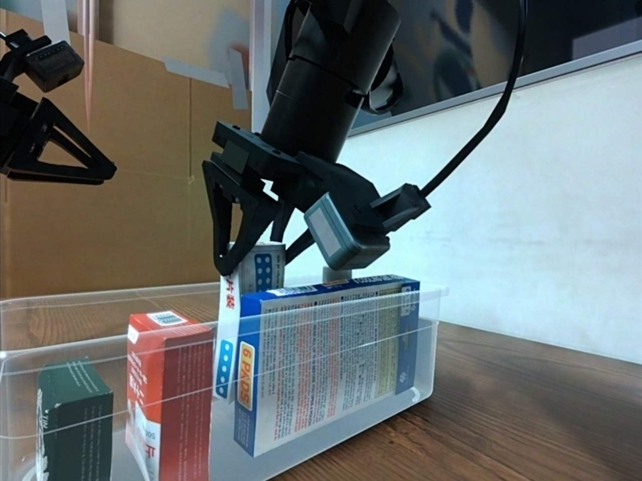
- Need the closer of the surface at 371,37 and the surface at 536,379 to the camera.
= surface at 371,37
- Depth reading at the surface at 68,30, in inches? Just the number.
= 31.3
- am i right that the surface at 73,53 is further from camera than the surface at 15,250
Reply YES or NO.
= NO
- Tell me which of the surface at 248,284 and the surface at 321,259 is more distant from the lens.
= surface at 321,259
